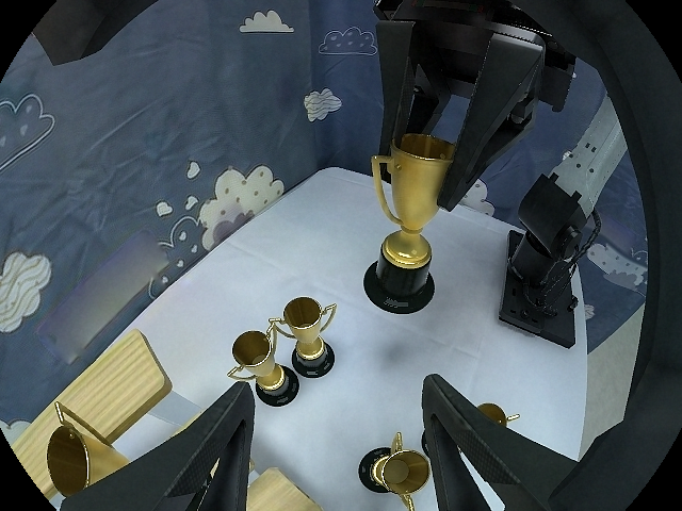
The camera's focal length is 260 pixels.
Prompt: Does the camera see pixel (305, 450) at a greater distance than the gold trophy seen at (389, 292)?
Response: Yes

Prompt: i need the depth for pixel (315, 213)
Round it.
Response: 47cm

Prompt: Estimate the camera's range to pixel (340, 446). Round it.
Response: 21cm

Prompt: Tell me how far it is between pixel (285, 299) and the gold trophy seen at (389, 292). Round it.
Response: 21cm

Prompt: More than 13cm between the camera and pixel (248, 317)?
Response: Yes

